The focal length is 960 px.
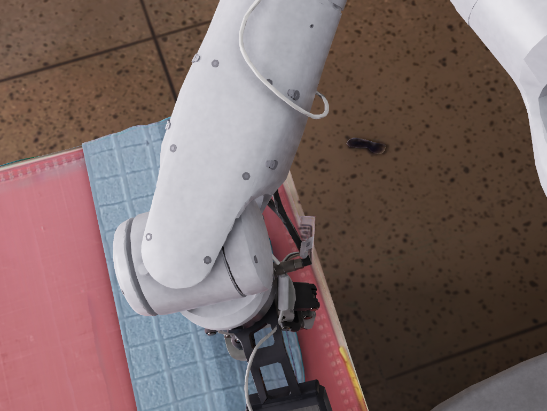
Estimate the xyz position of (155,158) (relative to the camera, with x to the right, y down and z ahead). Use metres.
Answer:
(-0.130, -0.052, 1.066)

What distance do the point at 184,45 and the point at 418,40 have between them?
19.52 inches

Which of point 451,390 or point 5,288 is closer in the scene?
point 5,288

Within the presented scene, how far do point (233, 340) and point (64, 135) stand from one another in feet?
3.925

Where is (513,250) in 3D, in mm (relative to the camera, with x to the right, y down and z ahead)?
(463, 87, 1861)

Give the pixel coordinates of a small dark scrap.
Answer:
[372,146]

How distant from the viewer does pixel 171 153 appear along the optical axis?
0.639m

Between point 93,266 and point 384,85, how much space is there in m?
1.109

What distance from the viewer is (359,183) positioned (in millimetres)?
1913

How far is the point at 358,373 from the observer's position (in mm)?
1761

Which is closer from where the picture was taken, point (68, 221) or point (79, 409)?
point (79, 409)

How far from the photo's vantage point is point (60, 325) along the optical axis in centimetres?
100.1

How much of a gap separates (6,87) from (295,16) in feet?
4.841

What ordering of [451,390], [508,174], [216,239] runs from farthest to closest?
[508,174] > [451,390] > [216,239]

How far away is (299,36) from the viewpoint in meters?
0.634

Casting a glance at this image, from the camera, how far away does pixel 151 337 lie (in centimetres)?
98.8

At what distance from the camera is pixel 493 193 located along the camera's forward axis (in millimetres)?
1908

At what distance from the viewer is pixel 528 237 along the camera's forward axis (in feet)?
6.141
